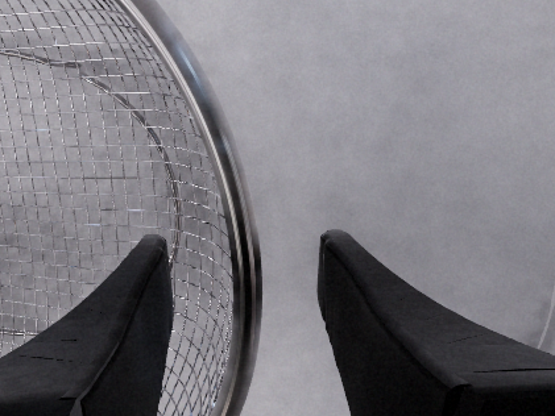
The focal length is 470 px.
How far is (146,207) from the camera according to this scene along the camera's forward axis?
0.598 ft

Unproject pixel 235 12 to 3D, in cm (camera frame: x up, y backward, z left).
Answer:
(6.8, -15.4, 1.5)

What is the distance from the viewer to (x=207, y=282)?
18.4 centimetres

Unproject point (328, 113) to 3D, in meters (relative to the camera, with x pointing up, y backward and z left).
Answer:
(0.033, -0.156, -0.016)

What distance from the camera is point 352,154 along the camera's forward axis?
6.20 inches

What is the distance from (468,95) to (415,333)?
96mm

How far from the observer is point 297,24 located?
150 millimetres

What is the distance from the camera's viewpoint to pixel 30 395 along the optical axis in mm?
55

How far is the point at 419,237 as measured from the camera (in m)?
0.160

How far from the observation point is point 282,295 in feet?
0.584

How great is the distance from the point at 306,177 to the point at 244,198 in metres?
0.068

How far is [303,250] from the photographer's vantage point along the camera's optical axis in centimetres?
17.1

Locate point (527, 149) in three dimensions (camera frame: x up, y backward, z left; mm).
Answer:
(19, -145, -74)

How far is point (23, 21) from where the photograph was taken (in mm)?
174
